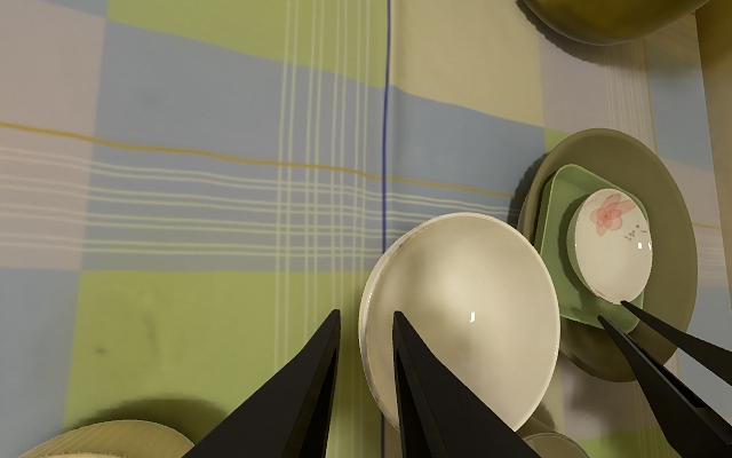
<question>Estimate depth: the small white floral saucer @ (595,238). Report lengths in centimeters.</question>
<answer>22.7 cm</answer>
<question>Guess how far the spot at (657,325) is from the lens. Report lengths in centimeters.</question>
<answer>15.1 cm</answer>
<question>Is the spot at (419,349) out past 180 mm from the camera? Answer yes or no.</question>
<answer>no</answer>
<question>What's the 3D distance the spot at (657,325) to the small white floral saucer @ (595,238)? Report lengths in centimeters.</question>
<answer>9.8 cm</answer>
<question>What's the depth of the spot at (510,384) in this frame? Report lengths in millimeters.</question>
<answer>148 mm</answer>
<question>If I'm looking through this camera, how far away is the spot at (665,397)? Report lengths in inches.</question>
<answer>5.3 in</answer>
